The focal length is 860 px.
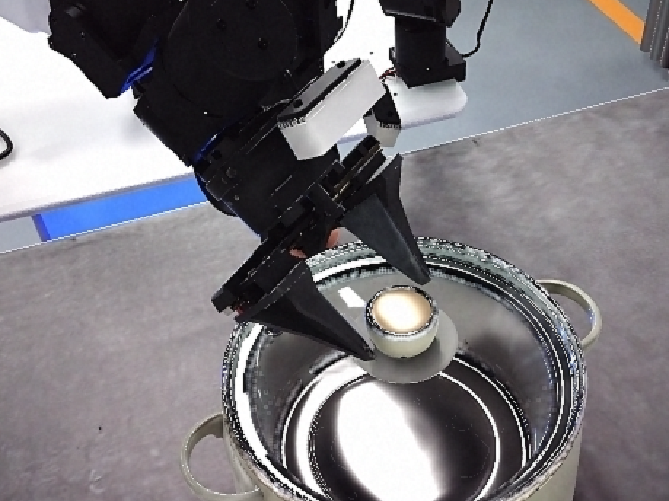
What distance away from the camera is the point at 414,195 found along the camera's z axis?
2.929 ft

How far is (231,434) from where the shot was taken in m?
0.537

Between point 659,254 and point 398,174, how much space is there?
38.3 centimetres

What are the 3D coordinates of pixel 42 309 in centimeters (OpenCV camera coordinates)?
(-27.4, 5.6, 81.0)

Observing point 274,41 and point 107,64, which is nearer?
point 274,41

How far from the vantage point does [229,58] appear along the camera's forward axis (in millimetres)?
431

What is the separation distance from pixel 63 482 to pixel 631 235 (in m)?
0.560

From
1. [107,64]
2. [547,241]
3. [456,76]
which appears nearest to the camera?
[107,64]

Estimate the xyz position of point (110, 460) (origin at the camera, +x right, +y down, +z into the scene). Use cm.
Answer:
(-17.9, 16.8, 68.5)

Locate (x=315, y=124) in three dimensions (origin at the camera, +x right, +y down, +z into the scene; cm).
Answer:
(-1.0, -6.5, 44.2)

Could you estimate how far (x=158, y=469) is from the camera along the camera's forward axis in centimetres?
67.6

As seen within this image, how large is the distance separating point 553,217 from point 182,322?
37.7 cm

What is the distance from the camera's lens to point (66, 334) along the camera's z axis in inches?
30.92

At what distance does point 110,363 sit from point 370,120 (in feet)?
1.027

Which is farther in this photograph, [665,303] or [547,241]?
[547,241]

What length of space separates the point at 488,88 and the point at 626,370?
1730 millimetres

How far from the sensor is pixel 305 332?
20.14 inches

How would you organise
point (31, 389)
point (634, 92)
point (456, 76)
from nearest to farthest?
point (31, 389) < point (456, 76) < point (634, 92)

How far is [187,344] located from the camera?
2.517 feet

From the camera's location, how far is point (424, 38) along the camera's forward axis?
977mm

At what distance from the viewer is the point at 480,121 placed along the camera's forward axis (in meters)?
2.240

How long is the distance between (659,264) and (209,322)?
16.60 inches
